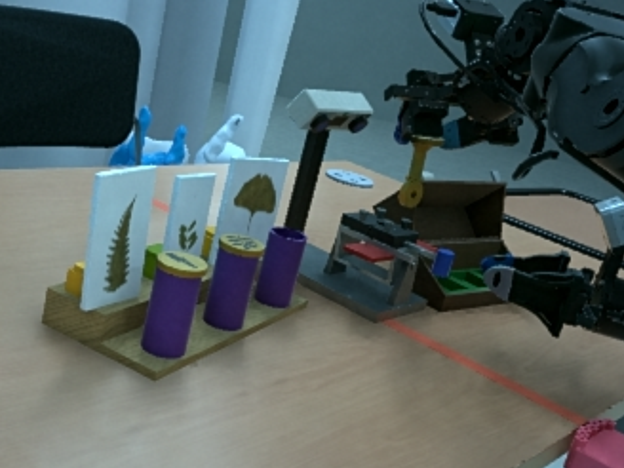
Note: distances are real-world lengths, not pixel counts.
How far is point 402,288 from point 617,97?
1.376ft

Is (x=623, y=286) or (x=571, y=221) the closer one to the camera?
(x=623, y=286)

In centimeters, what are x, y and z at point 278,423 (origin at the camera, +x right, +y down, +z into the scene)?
(-2.4, 13.9, 63.4)

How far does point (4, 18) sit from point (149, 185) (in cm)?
101.2

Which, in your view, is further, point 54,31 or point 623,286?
point 54,31

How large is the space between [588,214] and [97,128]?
0.978 metres

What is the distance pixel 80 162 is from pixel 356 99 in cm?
148.0

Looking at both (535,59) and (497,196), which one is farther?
(497,196)

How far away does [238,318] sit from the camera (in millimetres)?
748

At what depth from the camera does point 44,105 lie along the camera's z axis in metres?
1.628

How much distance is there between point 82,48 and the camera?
1670mm

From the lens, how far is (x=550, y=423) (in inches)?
29.84

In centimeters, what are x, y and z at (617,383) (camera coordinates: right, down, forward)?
(30.1, 14.9, 89.0)

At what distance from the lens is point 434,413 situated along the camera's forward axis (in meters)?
0.717

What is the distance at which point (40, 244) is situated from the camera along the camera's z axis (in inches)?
33.50

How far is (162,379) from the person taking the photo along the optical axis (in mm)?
651

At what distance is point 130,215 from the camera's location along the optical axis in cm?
66.5
